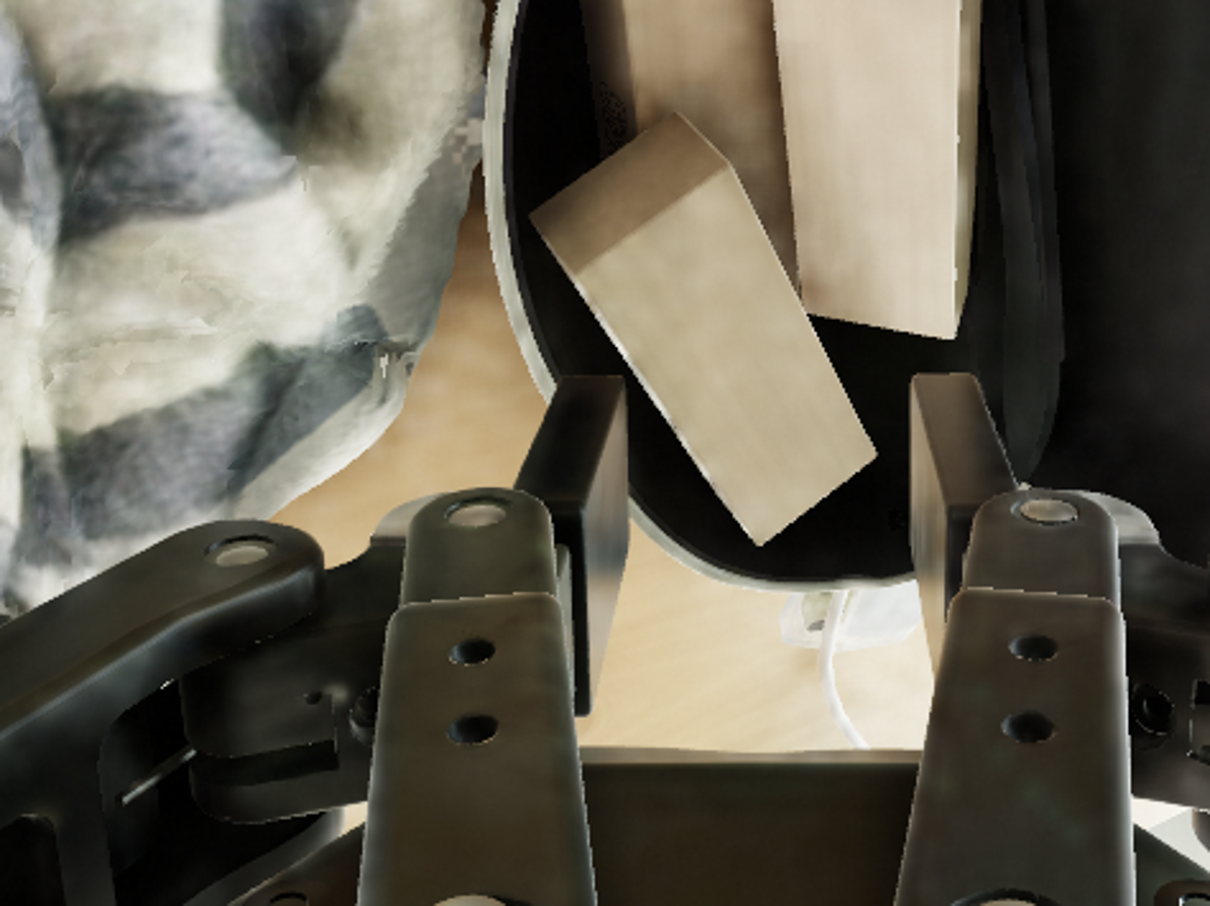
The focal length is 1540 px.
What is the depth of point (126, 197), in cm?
19.0
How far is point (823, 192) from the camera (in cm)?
22.3
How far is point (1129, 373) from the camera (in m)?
0.26
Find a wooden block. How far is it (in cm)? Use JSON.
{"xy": [682, 333], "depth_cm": 21.1}
